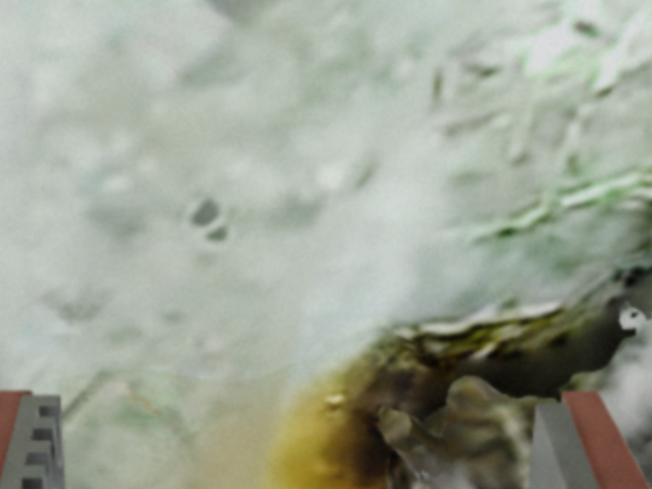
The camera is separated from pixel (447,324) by 24 cm.
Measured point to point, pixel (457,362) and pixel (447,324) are 1 cm apart.
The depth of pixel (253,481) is 25 cm.
